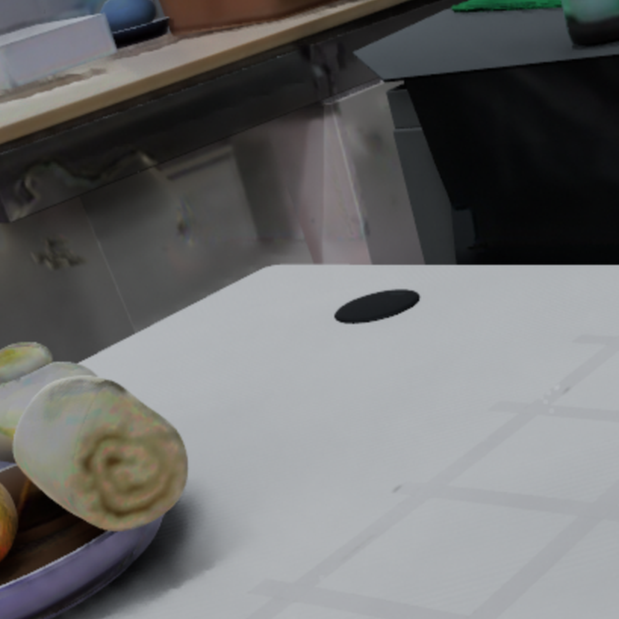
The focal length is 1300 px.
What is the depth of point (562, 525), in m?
0.55
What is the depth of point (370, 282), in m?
0.95
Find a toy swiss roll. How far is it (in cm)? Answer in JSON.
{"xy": [126, 439], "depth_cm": 55.1}
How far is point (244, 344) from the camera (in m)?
0.88
